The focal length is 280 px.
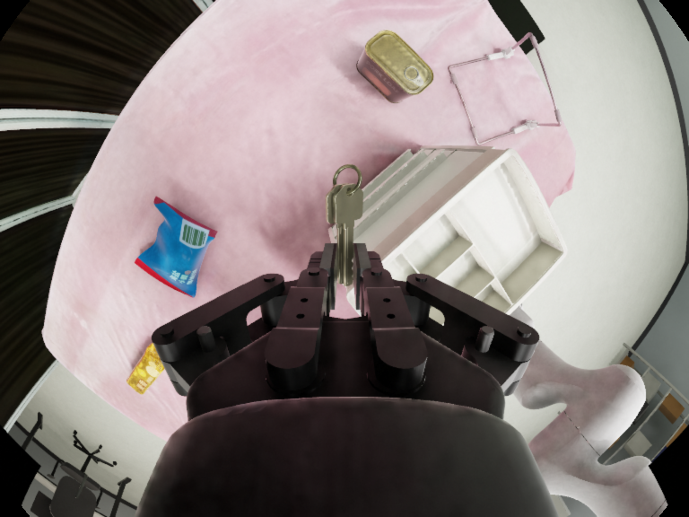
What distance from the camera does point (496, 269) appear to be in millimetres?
277

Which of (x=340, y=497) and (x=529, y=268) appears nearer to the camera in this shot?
(x=340, y=497)

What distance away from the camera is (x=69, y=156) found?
674mm

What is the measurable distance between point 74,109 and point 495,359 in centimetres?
115.1

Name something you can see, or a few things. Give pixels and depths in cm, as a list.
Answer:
- grey metal rod stand (506,52): 34.6 cm
- blue snack bag (179,237): 37.5 cm
- keys (345,194): 14.1 cm
- meat can (393,58): 29.2 cm
- yellow biscuit package (149,372): 46.4 cm

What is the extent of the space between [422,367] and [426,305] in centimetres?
5.5

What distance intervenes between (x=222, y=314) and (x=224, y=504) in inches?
3.02

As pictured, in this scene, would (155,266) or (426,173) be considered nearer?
(426,173)

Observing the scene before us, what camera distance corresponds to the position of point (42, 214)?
0.733 m

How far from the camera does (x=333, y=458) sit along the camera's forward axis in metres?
0.022

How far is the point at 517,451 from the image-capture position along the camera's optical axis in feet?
0.085

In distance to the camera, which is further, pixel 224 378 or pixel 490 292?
pixel 490 292

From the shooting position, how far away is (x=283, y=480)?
0.065ft

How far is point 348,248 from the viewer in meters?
0.155

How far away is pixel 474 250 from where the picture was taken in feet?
0.812

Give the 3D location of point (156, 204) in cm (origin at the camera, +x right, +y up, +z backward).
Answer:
(-29.1, 8.4, -36.2)

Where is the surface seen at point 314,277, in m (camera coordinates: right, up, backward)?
(-0.012, -0.008, -0.114)

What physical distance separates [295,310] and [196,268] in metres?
0.406
